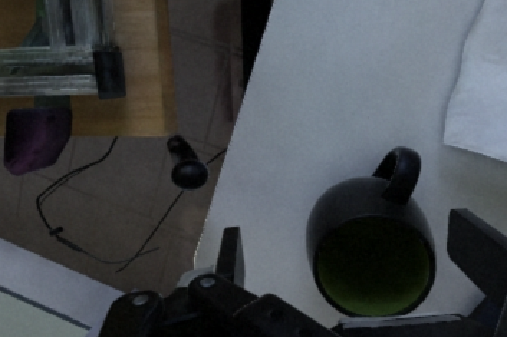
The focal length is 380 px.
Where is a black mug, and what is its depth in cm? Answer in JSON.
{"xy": [369, 257], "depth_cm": 37.5}
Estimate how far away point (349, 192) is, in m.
0.303
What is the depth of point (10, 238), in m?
1.415
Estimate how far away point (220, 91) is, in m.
1.142
